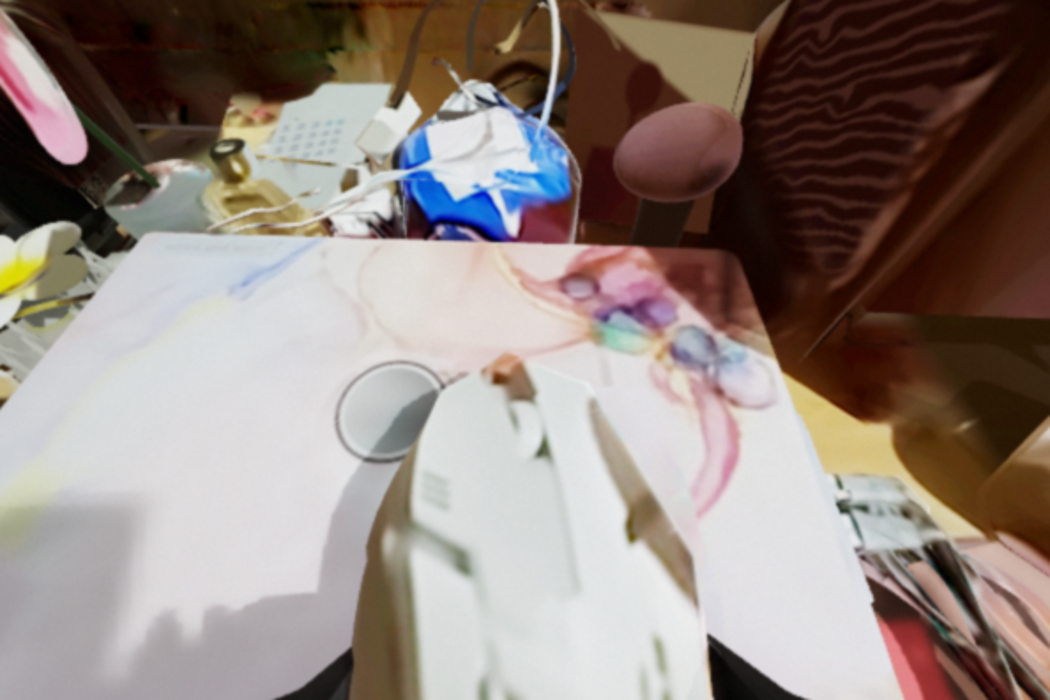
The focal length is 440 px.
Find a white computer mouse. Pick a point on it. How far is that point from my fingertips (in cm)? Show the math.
Where the fingertips would meet: at (536, 622), depth: about 11.6 cm
White computer mouse: at (543, 518), depth: about 10.0 cm
Ahead = object depth - fingertip depth = 10.0 - 11.6 = -1.6 cm
Right of the fingertips: about 0.1 cm
Down from the fingertips: about -3.4 cm
Total distance = sqrt(ahead^2 + right^2 + down^2) = sqrt((-1.6)^2 + 0.1^2 + (-3.4)^2) = 3.8 cm
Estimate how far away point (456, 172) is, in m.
0.226
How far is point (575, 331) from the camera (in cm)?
20.7
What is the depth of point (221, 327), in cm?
20.9
